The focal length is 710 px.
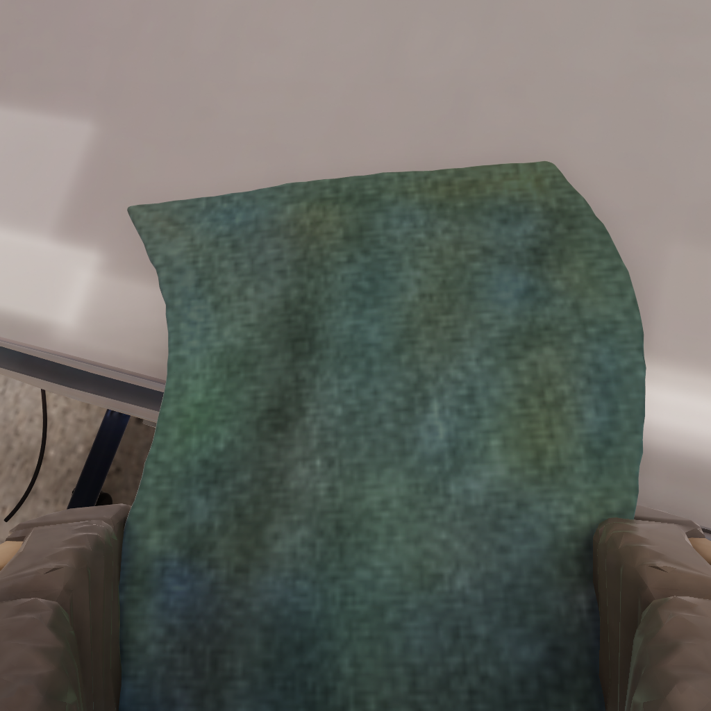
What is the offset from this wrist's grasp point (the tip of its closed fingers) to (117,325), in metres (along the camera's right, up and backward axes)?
(-0.060, 0.040, -0.070)

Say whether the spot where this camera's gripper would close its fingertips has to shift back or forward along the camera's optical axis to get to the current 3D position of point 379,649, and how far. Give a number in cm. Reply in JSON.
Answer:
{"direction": "back", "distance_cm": 2.1}

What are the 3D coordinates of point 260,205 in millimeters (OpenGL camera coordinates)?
(-15, 24, -112)

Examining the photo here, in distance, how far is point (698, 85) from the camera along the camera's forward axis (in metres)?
0.164

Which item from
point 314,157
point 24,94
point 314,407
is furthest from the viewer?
point 24,94

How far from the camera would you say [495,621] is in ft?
0.288

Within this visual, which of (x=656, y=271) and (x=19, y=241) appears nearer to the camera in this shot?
(x=656, y=271)

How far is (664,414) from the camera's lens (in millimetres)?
147

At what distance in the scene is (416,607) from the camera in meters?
0.089

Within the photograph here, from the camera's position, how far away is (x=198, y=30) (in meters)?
0.198

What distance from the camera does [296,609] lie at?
0.300 feet

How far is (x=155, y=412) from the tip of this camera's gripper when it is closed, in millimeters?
227

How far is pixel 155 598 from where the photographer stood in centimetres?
9.4

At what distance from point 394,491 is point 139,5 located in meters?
0.175

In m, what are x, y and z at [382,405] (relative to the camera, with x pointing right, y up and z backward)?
(0.004, -0.007, -0.099)

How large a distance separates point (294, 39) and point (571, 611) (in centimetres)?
16.1

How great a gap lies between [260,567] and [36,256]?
131 millimetres

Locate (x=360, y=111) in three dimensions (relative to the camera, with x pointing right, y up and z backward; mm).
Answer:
(1, 62, -180)

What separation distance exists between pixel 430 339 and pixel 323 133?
9.8cm

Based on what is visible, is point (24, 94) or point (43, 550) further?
point (24, 94)

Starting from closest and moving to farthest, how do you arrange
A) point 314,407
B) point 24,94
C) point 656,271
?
point 314,407 < point 656,271 < point 24,94

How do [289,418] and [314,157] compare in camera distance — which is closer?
[289,418]

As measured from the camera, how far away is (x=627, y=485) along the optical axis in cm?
9.2

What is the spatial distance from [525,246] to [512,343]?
1.5 centimetres

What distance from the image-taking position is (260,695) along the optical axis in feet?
0.290

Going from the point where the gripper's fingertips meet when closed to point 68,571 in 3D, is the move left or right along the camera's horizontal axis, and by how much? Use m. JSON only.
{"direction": "left", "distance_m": 0.028}

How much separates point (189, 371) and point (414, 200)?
1.68 inches
